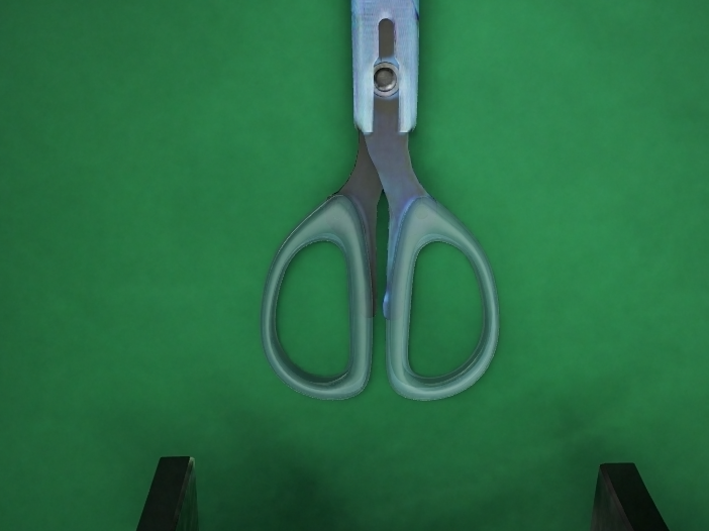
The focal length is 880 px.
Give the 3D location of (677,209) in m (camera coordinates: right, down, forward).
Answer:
(0.086, -0.015, 0.237)

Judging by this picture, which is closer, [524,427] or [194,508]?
[194,508]

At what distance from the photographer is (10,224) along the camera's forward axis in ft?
0.769

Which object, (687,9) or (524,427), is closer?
(687,9)

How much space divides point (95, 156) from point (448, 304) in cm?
10.3

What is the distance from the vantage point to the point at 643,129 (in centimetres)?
23.2

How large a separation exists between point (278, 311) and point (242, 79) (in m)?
0.063

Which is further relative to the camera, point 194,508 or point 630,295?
point 630,295

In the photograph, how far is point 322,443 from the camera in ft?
0.828

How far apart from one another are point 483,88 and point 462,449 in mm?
101

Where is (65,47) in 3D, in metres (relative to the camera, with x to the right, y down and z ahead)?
(-0.074, -0.056, 0.225)

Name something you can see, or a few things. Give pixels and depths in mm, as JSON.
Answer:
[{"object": "blue scissors", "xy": [382, 162], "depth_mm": 228}]

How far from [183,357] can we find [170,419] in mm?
19

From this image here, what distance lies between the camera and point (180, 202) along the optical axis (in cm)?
23.5

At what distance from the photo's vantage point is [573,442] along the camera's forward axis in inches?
9.78

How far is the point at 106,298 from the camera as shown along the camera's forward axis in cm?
24.0

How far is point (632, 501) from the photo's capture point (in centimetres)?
16.3

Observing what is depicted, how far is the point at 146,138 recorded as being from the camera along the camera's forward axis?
0.230 m
